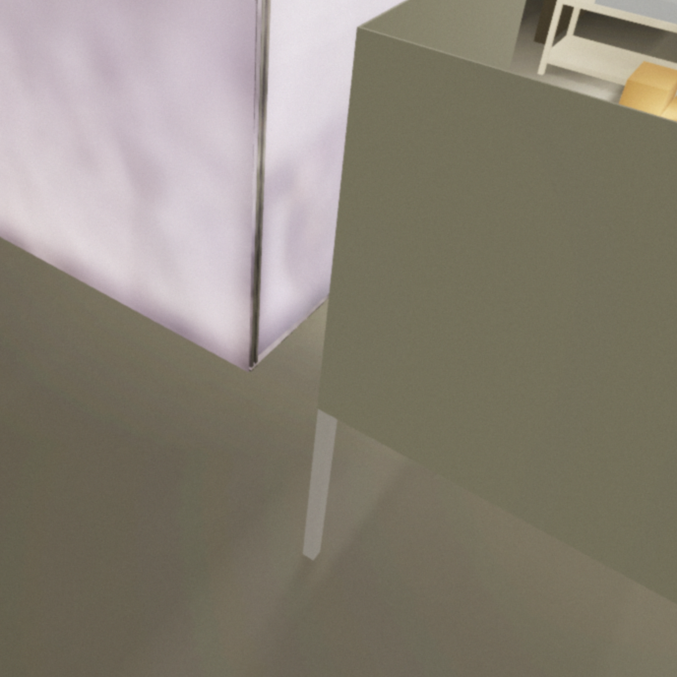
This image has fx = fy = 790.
Tell me the distance from the camera to the surface at (41, 92). I need it in metres. No need to be exact. -> Approx. 1.9 m.
Tell me if the surface at (230, 288) is beyond 0.9 m from the camera. Reply YES or NO. -> YES.
Camera-to-surface at (316, 255) range, in metres? No need to be exact. -> Approx. 2.2 m.
How far is the surface at (245, 164) located from the surface at (99, 106), in metres? No need to be exact. -> Approx. 0.4 m.
Is the surface at (99, 106) more than 3 m from where the picture was taken? Reply YES or NO. -> NO.
How far is the surface at (244, 287) from me, looking through this camera, in metres? No need to be exact. -> Approx. 1.9 m.
How far off is the surface at (245, 164) from whoever took this picture, in metres? No need to be exact. -> Approx. 1.7 m.
